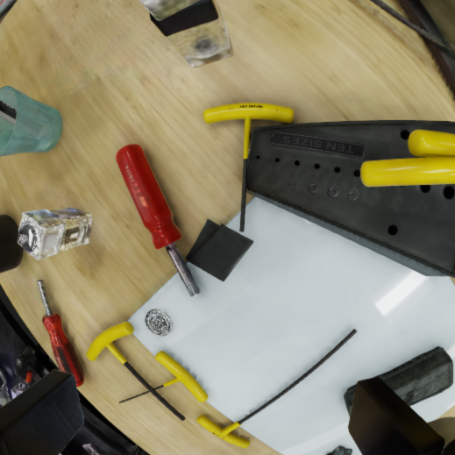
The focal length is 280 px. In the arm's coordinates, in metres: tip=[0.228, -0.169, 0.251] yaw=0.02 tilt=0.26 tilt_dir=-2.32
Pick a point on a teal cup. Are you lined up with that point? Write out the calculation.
Teal cup: at (27, 132)
Where the gripper would land: (259, 260)
Offset right in the picture: about -0.228 m
Offset up in the picture: about 0.126 m
Picture right, in the arm's axes = (cos(yaw), sin(yaw)) = (cos(0.02), sin(0.02)) = (1.000, 0.020)
Picture up, in the arm's axes = (-sin(yaw), cos(yaw)) = (-0.020, 1.000)
Move = offset right * picture right + offset up * picture up = -0.228 * (1.000, 0.020) + 0.126 * (-0.020, 1.000) = (-0.231, 0.121) m
Target = tip + move = (0.228, -0.169) + (-0.231, 0.121) = (-0.003, -0.048) m
Distance to move = sqrt((-0.231)^2 + 0.121^2) = 0.261 m
Lined up (within 0.02 m)? 0.261 >= 0.02, so no
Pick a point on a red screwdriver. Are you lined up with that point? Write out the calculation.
Red screwdriver: at (167, 231)
Where the gripper would land: (259, 260)
Offset right in the picture: about -0.078 m
Offset up in the picture: about 0.028 m
Picture right, in the arm's axes = (cos(yaw), sin(yaw)) = (cos(0.02), sin(0.02)) = (1.000, 0.020)
Picture up, in the arm's axes = (-sin(yaw), cos(yaw)) = (-0.020, 1.000)
Move = offset right * picture right + offset up * picture up = -0.078 * (1.000, 0.020) + 0.028 * (-0.020, 1.000) = (-0.079, 0.026) m
Target = tip + move = (0.228, -0.169) + (-0.079, 0.026) = (0.149, -0.143) m
Distance to move = sqrt((-0.079)^2 + 0.026^2) = 0.083 m
Lined up (within 0.02 m)? 0.083 >= 0.02, so no
